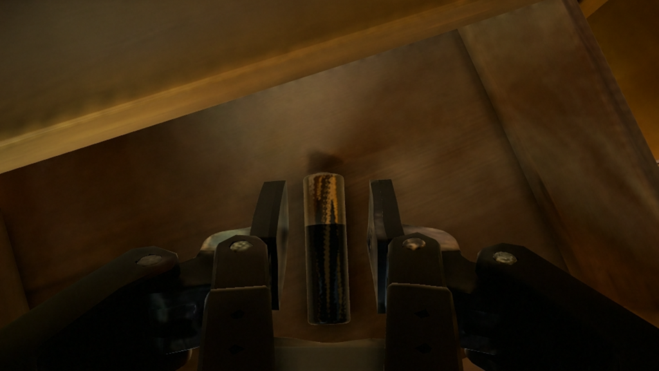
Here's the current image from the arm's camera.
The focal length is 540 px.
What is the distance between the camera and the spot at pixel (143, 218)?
Around 18.4 centimetres.
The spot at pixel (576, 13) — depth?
Around 15.4 centimetres.
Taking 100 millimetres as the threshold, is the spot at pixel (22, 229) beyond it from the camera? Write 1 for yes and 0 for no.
1
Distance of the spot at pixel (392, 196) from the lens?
About 15.0 centimetres from the camera.
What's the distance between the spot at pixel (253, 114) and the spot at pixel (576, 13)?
~10.9 centimetres
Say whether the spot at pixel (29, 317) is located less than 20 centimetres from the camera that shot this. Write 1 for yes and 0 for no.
1
